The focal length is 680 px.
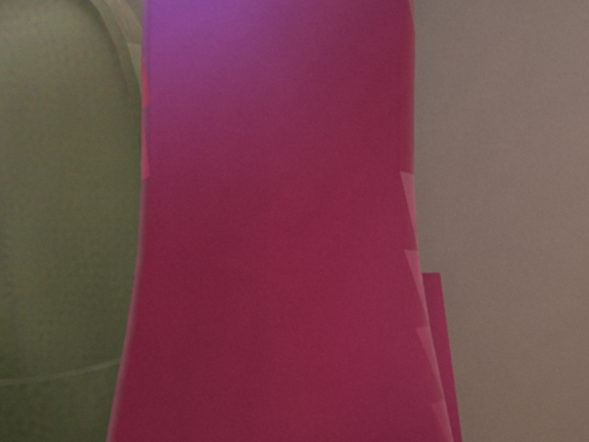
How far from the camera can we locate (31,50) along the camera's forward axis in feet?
0.749

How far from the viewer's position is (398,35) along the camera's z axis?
0.179m

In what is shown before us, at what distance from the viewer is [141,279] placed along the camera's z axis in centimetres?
17.7

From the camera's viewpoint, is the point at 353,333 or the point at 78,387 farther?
the point at 78,387

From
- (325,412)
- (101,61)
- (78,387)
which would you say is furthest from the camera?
(101,61)

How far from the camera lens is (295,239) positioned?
174 mm

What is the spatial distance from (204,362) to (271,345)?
0.018 meters

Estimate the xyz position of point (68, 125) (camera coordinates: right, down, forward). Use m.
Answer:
(-0.076, -0.032, 0.230)

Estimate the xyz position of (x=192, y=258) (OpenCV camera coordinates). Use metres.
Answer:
(-0.026, 0.010, 0.176)

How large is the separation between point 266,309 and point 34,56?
124mm

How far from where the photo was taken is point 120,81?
22.2 centimetres

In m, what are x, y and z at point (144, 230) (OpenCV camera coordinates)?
(-0.039, 0.003, 0.179)

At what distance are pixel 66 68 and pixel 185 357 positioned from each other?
11.1cm

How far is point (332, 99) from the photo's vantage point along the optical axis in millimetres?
178

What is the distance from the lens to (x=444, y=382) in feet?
0.603

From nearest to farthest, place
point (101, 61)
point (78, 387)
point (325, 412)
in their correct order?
1. point (325, 412)
2. point (78, 387)
3. point (101, 61)

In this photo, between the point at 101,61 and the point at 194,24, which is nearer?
the point at 194,24

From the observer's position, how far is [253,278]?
17.4 centimetres

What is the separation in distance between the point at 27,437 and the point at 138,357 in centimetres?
5.8

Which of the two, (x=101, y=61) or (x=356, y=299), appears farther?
(x=101, y=61)

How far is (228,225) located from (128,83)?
0.068 metres

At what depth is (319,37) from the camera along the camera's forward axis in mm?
181

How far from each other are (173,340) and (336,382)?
0.043 meters
